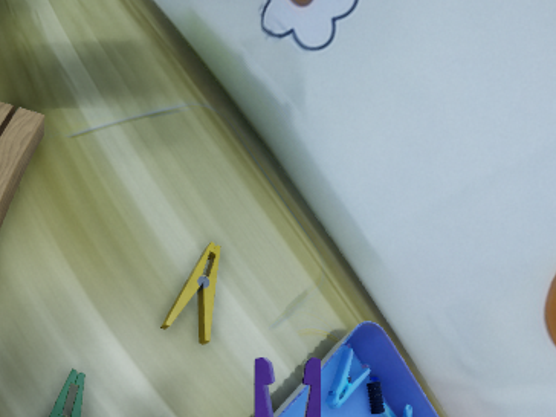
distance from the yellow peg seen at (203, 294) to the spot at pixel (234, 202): 9.4 cm.
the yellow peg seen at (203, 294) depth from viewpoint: 22.5 cm.
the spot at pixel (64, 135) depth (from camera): 23.3 cm.
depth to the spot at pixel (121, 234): 22.5 cm.
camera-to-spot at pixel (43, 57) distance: 25.2 cm.
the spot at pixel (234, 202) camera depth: 29.5 cm.
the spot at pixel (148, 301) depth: 21.3 cm.
